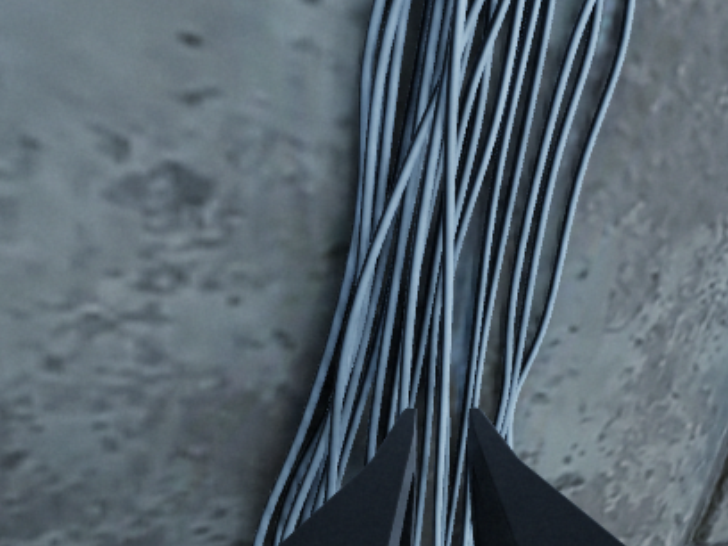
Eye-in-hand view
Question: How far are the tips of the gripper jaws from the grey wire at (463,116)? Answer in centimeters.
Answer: 8.8 cm

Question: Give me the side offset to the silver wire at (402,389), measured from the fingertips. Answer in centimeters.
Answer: 1.2 cm left

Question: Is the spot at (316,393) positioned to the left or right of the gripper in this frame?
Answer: left

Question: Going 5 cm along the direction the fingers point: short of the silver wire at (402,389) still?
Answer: no

